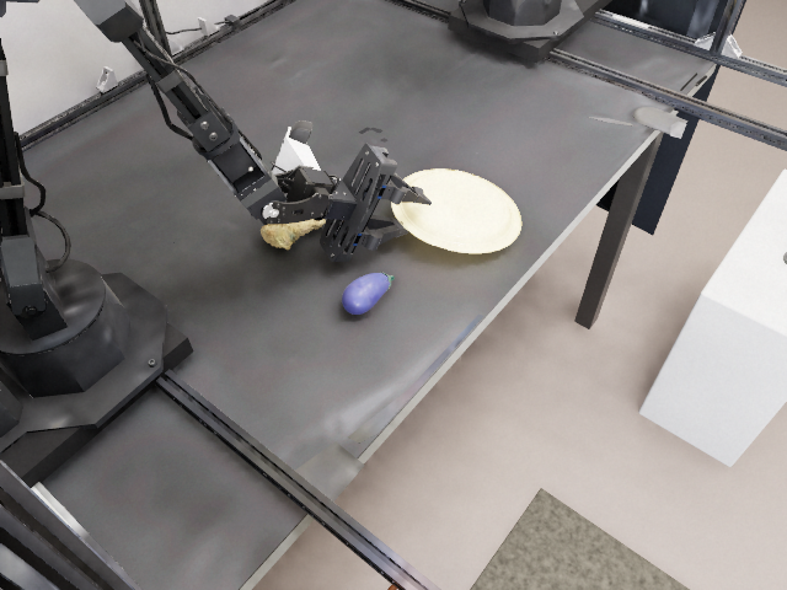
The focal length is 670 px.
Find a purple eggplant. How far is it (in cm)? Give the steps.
Location: (359, 293)
Endpoints: (356, 279), (378, 301)
Size in the image = sqrt((378 - 356)^2 + (301 - 279)^2) = 31 px
Actual size: about 3.7 cm
Distance = focal length * actual size / size in the image = 670 * 3.7 / 31 = 80.0 cm
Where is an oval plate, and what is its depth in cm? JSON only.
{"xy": [465, 209], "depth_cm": 87.6}
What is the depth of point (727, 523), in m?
1.384
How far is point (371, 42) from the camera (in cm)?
120.9
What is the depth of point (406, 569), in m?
0.599
